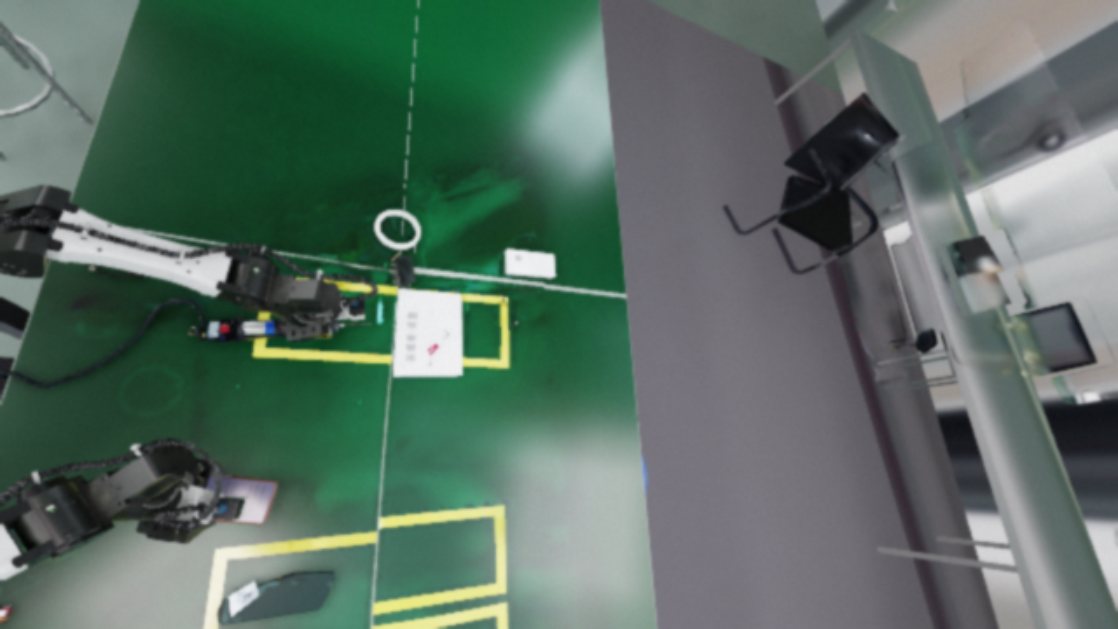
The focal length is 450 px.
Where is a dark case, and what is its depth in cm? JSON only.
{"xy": [310, 596], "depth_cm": 82.2}
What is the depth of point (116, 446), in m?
0.777
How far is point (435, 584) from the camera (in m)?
0.921
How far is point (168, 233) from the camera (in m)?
0.904
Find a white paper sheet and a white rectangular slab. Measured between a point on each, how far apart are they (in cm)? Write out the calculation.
White paper sheet: pixel (420, 320), depth ≈ 106.7 cm
White rectangular slab: pixel (519, 266), depth ≈ 120.3 cm
Difference across the image ≈ 26.6 cm
Depth difference = 120.3 − 106.7 = 13.6 cm
Total distance = √(difference across the image² + depth difference²) = √(26.6² + 13.6²) = 29.9 cm
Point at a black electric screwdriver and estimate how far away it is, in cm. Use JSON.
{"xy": [238, 334], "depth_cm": 87.3}
